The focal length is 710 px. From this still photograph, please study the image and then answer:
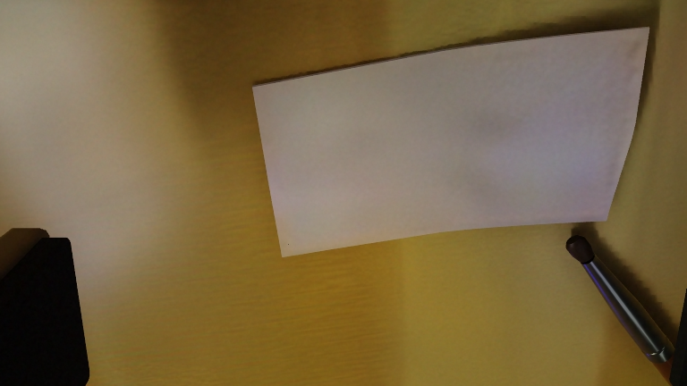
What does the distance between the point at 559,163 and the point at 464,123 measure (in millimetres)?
18

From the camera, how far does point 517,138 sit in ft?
0.40

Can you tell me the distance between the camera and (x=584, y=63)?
0.11 m

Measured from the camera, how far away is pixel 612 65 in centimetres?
11.2

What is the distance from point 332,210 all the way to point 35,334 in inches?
2.48

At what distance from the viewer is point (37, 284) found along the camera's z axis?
0.08 m

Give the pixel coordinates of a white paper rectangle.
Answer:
(456,124)

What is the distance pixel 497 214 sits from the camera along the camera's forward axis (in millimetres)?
132

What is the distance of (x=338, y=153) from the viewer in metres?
0.12

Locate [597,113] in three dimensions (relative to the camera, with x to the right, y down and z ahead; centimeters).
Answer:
(4.2, -1.3, 11.7)

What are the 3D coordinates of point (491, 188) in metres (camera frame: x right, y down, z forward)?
(0.027, -0.001, 0.129)

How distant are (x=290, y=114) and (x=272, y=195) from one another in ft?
0.05

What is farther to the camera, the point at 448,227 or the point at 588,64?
the point at 448,227

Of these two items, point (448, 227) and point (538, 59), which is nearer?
point (538, 59)

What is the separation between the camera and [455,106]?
0.391ft

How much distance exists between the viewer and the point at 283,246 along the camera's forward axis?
0.13 m

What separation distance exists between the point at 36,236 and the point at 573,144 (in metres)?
0.09

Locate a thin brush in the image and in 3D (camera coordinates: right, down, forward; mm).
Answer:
(645, 331), at (63, 29, 149)
